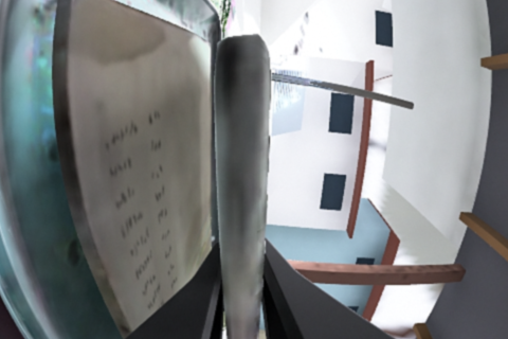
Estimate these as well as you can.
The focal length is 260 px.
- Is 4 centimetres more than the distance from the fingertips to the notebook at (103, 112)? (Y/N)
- N
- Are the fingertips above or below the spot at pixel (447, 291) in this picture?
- above
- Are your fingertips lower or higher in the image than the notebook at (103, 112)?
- lower
